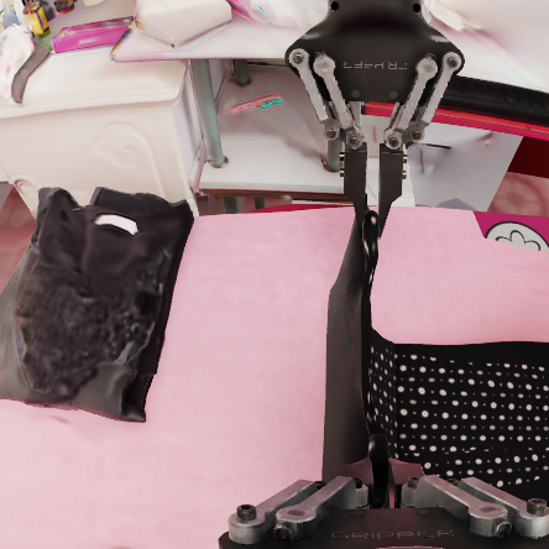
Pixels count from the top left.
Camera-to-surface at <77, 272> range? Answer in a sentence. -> From where the picture was taken, the surface at <77, 272> is about 53.0 centimetres away.
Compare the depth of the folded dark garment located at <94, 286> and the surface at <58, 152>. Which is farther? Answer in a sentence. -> Of the folded dark garment located at <94, 286> and the surface at <58, 152>, the one sitting further away is the surface at <58, 152>.
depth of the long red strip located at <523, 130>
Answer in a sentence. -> The long red strip located at <523, 130> sits 52.3 centimetres from the camera.
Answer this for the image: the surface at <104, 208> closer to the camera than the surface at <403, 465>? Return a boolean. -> false
